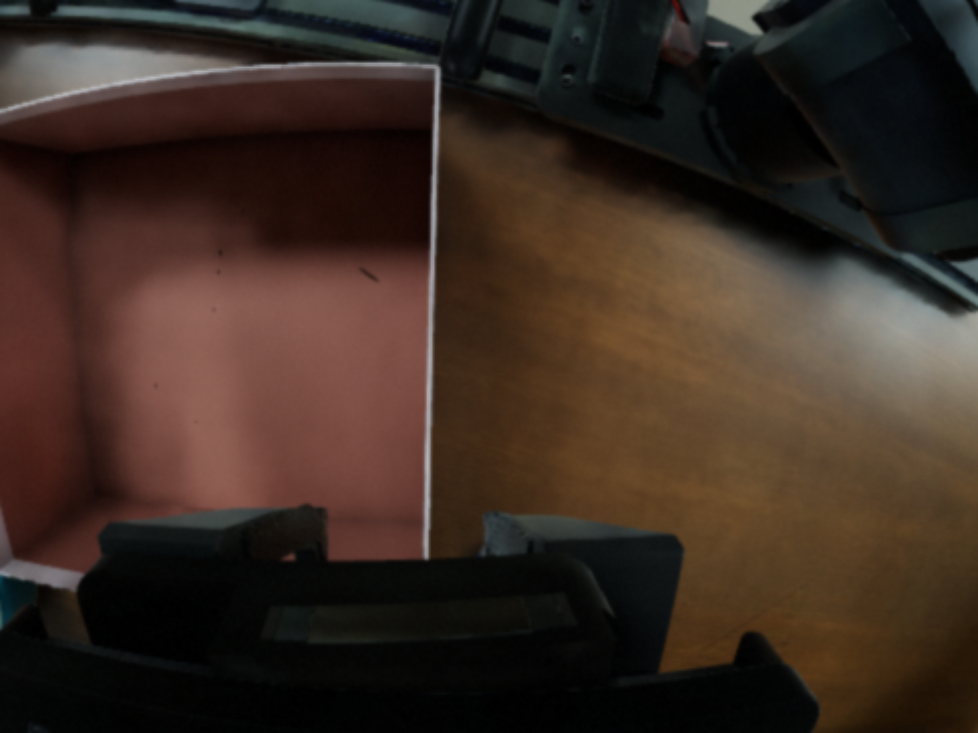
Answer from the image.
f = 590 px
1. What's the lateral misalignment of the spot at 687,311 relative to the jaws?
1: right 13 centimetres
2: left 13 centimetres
1
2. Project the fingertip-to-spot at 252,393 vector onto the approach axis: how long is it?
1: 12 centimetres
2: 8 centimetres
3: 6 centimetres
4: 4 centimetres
1
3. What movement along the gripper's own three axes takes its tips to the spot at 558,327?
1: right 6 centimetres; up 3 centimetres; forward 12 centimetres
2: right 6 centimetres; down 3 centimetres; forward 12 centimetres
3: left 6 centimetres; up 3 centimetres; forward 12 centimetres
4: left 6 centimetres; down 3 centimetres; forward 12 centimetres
1
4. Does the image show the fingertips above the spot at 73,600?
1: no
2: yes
2
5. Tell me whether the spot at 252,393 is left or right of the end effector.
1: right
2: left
2
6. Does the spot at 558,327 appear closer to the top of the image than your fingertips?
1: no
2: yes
2
